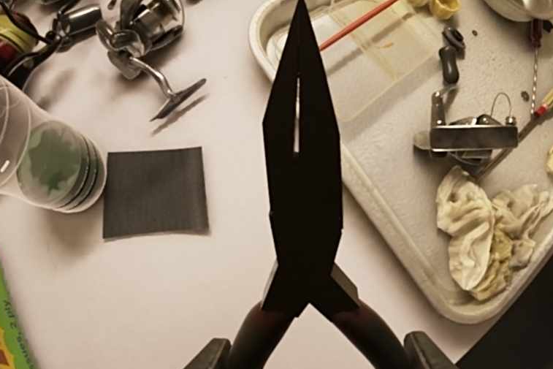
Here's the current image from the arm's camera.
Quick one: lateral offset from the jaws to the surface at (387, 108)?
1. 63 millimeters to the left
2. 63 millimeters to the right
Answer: 2. 63 millimeters to the right
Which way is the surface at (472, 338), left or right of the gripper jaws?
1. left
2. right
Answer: 2. right
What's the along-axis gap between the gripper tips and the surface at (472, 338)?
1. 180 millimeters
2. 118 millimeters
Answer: 2. 118 millimeters
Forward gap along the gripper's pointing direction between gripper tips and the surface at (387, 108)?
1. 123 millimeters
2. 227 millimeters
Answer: 2. 227 millimeters
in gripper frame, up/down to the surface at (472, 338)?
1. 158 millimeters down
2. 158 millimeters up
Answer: 1. 158 millimeters down
